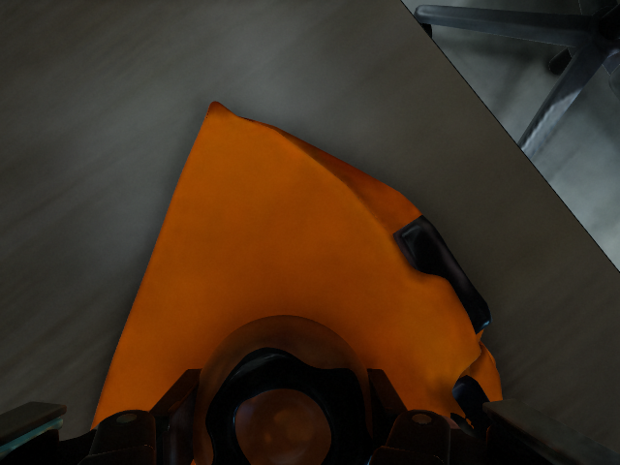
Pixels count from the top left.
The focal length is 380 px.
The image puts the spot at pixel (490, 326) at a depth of 6.1 in.
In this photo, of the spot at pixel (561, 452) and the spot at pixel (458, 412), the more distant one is the spot at pixel (458, 412).
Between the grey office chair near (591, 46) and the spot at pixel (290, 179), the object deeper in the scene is the grey office chair near (591, 46).
